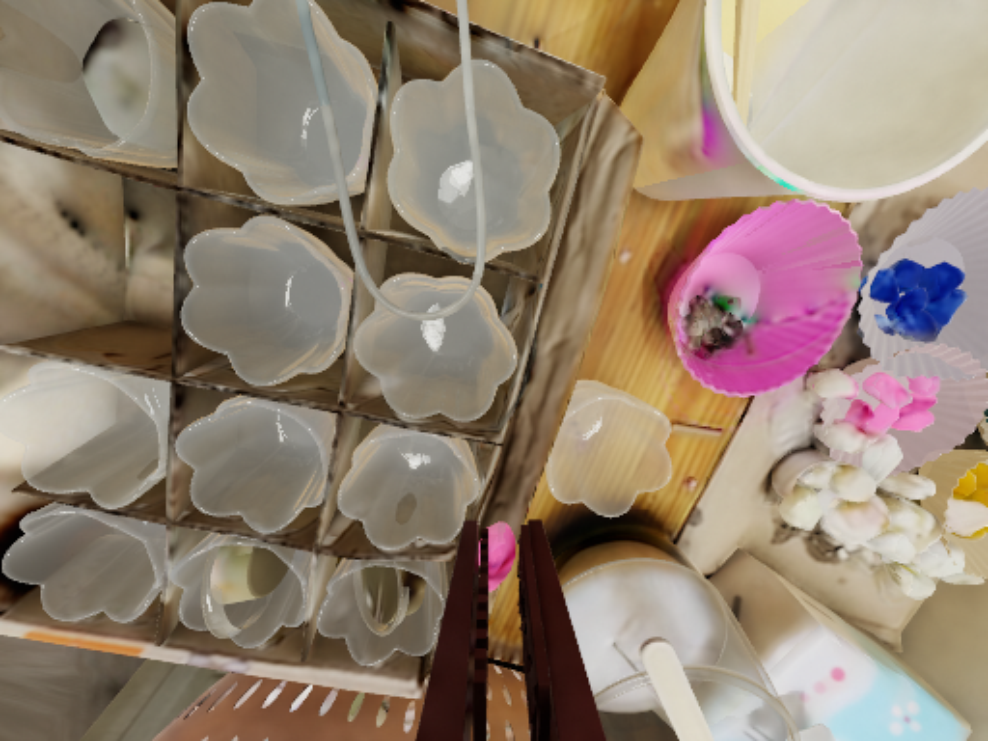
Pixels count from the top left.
[request] My fingers need to get to the pink cup at [815, 294]. Left or right, up or down, forward or back, by how much each? I need it in m.
[reply] right: 0.138m, up: 0.070m, forward: 0.077m
[request] Could you tell me how far to the left or right the translucent flower cup at [404, 494] is from the fingers? I need it in m.
[reply] left: 0.045m
